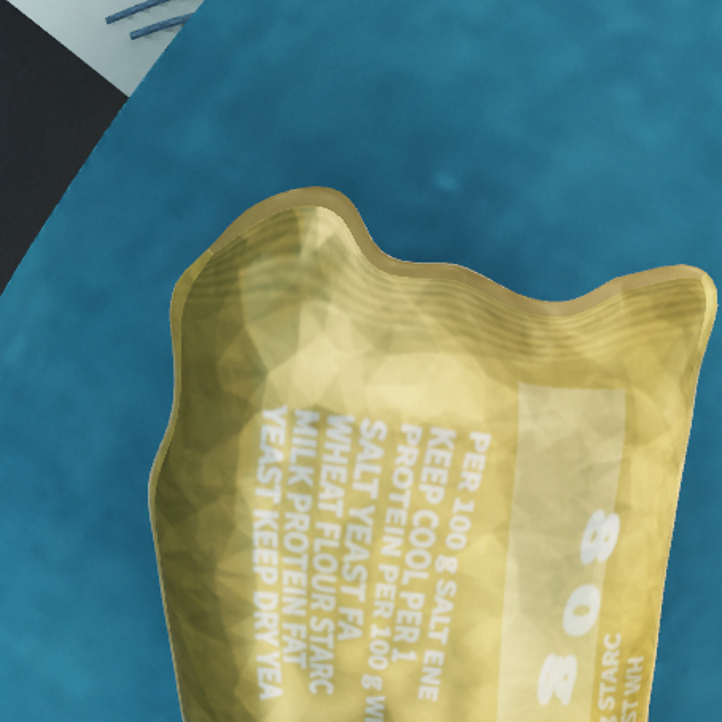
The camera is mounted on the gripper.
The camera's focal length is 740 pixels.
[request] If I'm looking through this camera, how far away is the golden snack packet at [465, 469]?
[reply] About 7.9 centimetres from the camera.
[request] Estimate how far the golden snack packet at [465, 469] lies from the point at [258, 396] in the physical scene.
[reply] Around 2.4 centimetres.
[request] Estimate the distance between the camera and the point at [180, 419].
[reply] 8.1 centimetres from the camera.
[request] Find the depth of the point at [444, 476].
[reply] That's 7.9 centimetres.
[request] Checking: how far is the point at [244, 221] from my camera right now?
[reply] The camera is 8.5 centimetres from the point at [244, 221].
